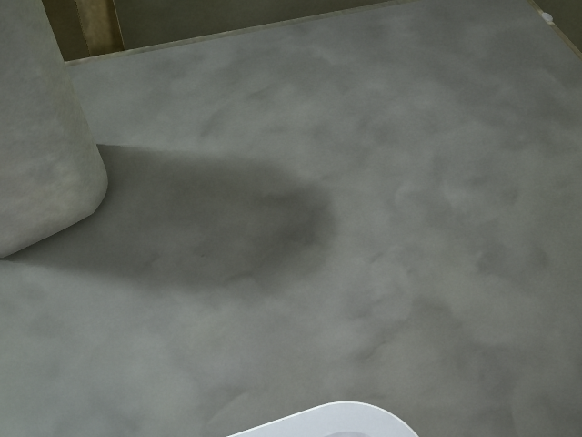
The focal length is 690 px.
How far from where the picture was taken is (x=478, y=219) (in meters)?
0.464

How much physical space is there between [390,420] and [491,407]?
195 millimetres

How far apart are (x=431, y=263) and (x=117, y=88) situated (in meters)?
0.292

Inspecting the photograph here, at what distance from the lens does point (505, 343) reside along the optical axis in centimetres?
40.4

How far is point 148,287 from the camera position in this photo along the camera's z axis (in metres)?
0.435

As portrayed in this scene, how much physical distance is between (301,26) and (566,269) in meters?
0.312

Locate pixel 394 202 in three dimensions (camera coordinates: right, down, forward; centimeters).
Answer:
(7.1, -1.1, 47.6)

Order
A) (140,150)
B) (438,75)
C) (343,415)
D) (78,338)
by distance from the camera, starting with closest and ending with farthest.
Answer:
(343,415) < (78,338) < (140,150) < (438,75)

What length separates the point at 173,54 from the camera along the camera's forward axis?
0.589 m

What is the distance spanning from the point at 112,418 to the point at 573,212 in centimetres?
32.3

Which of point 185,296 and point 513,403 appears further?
point 185,296

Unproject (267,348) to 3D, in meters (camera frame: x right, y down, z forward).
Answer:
(-0.014, 0.076, 0.406)

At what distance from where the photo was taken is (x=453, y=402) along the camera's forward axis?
38.1 centimetres

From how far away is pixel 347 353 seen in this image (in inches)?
15.83

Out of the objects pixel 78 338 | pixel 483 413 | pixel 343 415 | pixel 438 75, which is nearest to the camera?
pixel 343 415

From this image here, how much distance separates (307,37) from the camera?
0.599 meters

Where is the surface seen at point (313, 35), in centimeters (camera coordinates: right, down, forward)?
(1.9, -15.9, 60.1)

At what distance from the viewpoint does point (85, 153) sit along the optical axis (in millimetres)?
449

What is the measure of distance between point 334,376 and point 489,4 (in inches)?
15.70

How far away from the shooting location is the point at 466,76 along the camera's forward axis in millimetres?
560

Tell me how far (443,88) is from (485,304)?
20.3 cm

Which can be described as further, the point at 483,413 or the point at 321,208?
the point at 321,208

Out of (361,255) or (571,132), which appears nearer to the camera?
(361,255)
